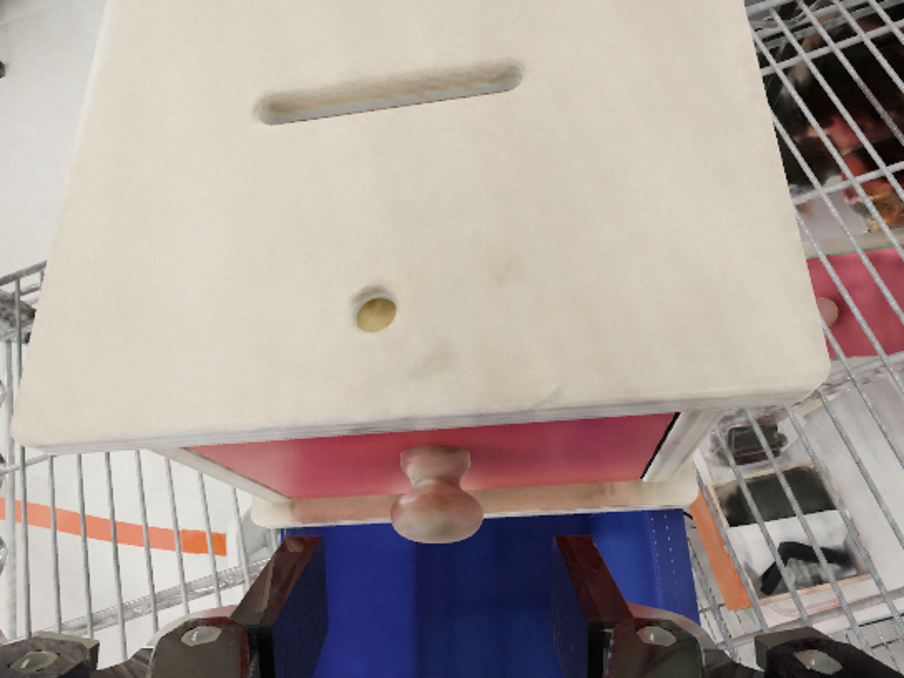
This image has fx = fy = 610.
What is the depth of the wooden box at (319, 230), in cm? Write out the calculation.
Real size ≈ 14.9 cm
Edges: (41, 287), (776, 139)
Size in pixels = sqrt((776 - 41)^2 + (287 - 139)^2) = 750 px
Depth = focal length * real size / size in pixels = 610 * 14.9 / 750 = 12.1 cm
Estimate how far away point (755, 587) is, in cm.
64.5
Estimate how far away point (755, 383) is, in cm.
9.9
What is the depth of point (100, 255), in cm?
13.0
